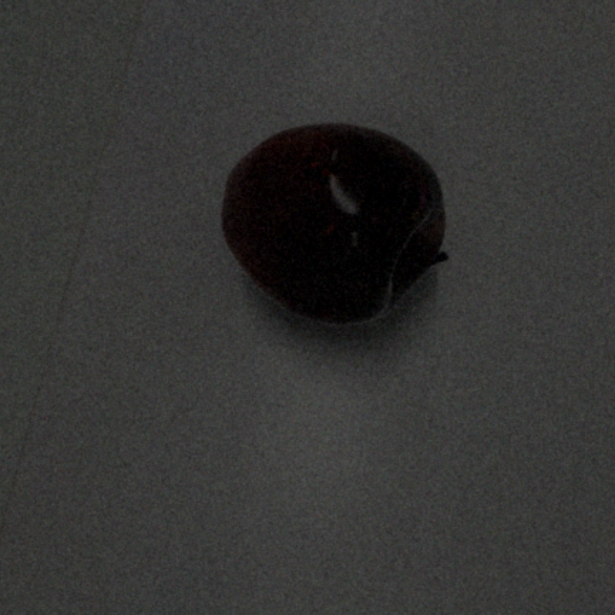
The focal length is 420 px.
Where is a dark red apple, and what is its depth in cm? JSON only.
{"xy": [311, 204], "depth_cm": 14.0}
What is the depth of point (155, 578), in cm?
18.6
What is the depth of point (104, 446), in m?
0.21
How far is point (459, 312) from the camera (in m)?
0.19
